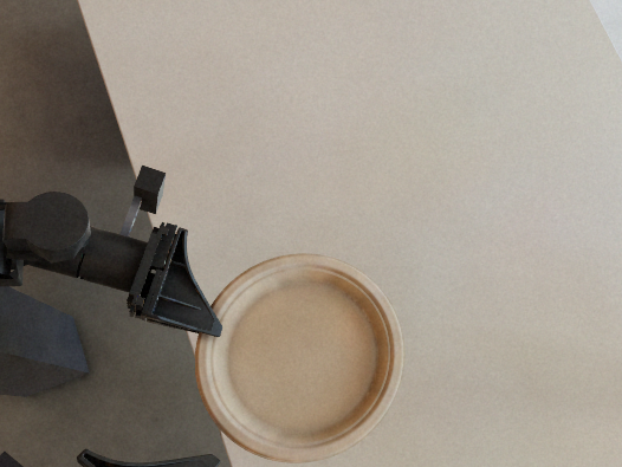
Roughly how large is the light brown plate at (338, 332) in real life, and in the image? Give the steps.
True size ≈ 22.7 cm
Edges: (224, 433), (375, 282)
Size in pixels = sqrt((375 - 224)^2 + (433 - 282)^2) = 214 px
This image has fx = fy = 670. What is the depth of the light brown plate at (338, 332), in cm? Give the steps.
Distance = focal length * true size / size in pixels = 670 * 22.7 / 214 = 71.1 cm
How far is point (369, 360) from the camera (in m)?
0.762
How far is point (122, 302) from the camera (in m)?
1.613
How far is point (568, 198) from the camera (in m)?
1.050
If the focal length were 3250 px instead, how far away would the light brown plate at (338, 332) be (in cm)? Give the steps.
Distance = focal length * true size / size in pixels = 3250 * 22.7 / 214 = 344.7 cm
